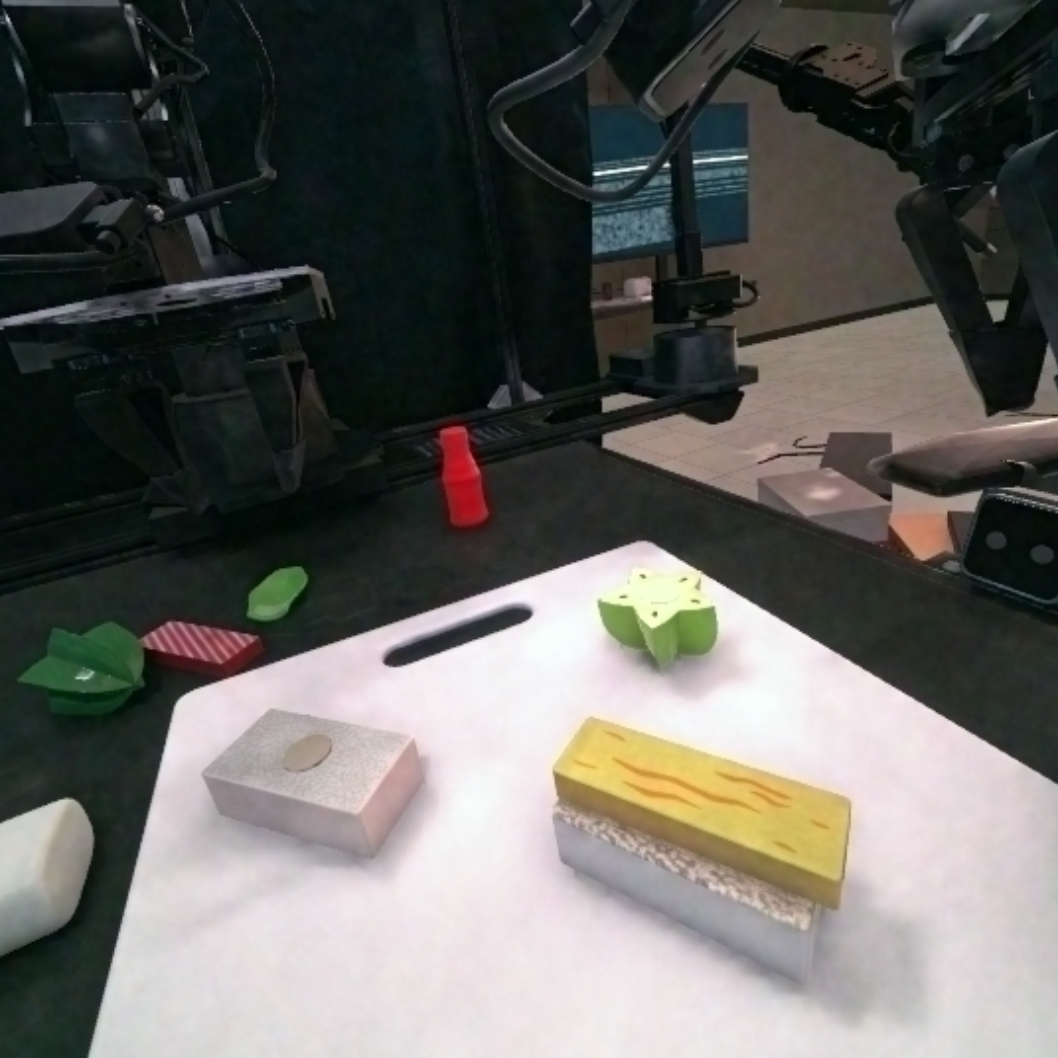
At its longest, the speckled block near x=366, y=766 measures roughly 7 cm.
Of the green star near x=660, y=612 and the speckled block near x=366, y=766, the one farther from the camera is the green star.
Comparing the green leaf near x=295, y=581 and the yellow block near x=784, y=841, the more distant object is the green leaf.
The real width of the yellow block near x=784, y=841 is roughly 4 cm.
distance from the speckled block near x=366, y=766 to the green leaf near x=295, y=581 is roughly 22 cm
